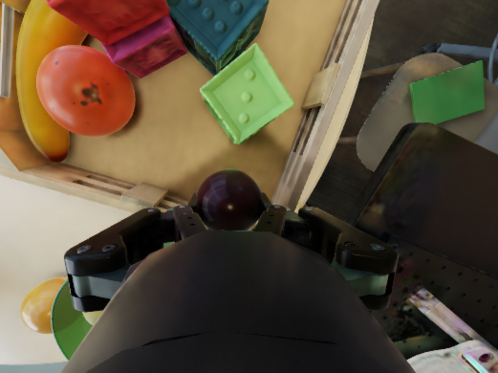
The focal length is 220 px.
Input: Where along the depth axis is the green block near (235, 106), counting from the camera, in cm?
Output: 17.5 centimetres
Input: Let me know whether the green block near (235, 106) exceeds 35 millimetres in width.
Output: Yep
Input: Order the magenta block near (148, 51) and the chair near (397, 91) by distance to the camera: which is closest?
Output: The magenta block
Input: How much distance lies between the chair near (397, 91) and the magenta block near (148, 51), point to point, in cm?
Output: 95.7 centimetres
